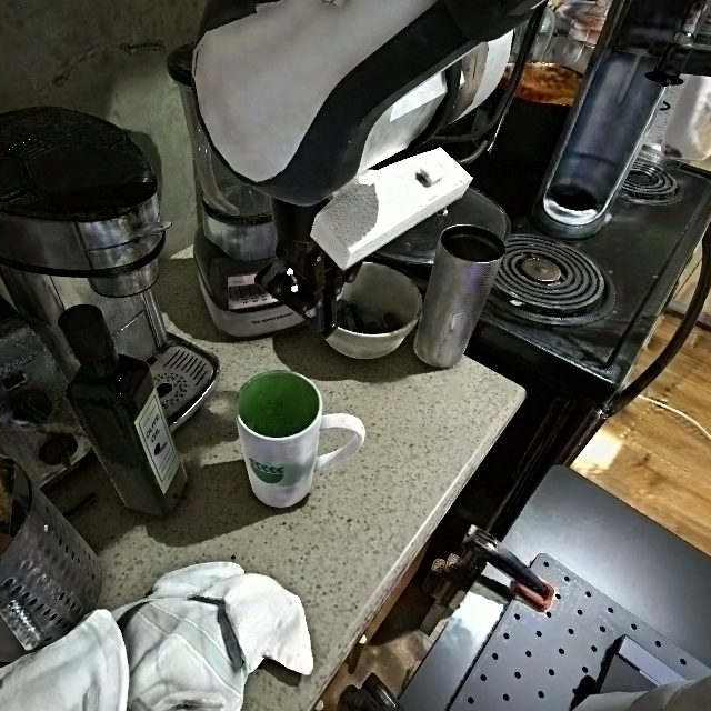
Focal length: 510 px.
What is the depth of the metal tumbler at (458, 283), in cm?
68.6
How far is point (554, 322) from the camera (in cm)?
73.3
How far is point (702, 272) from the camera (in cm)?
94.9
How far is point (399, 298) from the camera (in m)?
0.756
